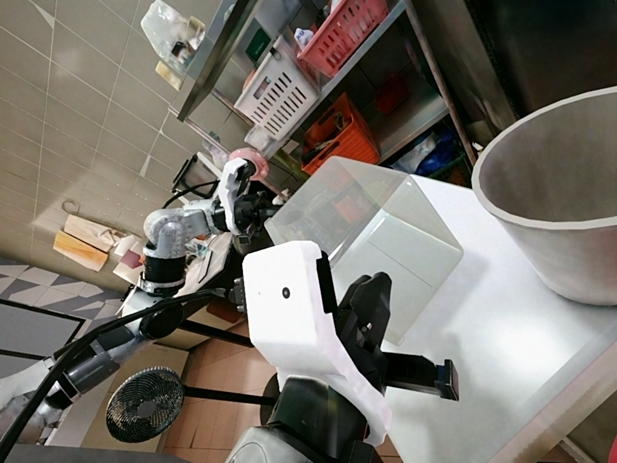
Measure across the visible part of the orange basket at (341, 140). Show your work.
True size ≈ 33.5 cm
Opposite edges: (303, 137), (368, 126)
Size in the image = √((368 - 303)² + (137 - 126)²) = 66 px
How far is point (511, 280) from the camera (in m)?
0.236
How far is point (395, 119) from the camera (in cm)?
104.5
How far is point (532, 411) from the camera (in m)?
0.188
